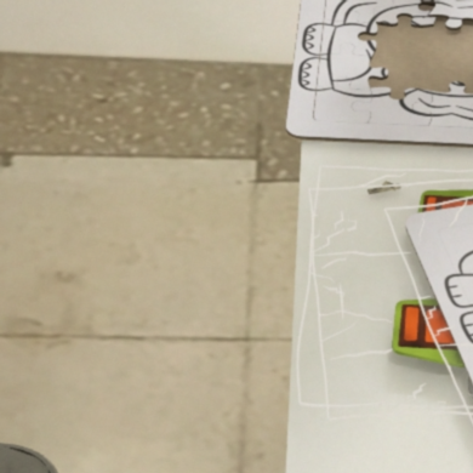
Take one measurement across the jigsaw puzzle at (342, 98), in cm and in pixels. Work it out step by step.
Actual size ~ 2.5 cm
Opposite edges: (315, 97), (371, 101)
Size in the image = sqrt((371 - 315)**2 + (101 - 97)**2) = 56 px
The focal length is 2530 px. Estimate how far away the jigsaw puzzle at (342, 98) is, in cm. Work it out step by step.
Distance from the camera = focal length * actual size / size in the image = 2530 * 2.5 / 56 = 112.9 cm
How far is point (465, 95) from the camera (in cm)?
115.9
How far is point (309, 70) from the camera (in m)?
1.17
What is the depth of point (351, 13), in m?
1.21
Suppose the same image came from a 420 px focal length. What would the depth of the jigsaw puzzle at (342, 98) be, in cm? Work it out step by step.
Distance from the camera = focal length * actual size / size in the image = 420 * 2.5 / 56 = 18.8 cm
